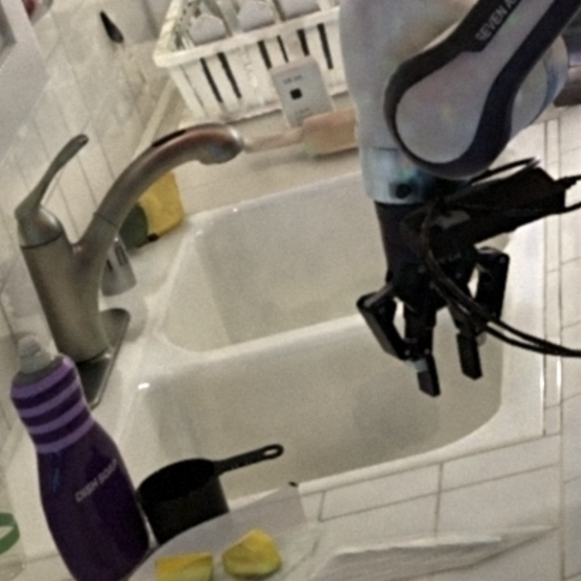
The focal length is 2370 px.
If I'm looking through this camera, how far away is the point at (236, 101) (meters)? A rough figure will do.
Answer: 3.2
How much farther away does the point at (103, 115) sit than the point at (174, 151) (meters)? A rough figure will do.
Answer: 0.5
how far the point at (103, 115) from the point at (260, 535)
Use meters. A rough figure will do.
Answer: 1.2
Looking at this photo, what's the depth of the point at (419, 150) (meters)? A rough figure will do.
Answer: 1.7
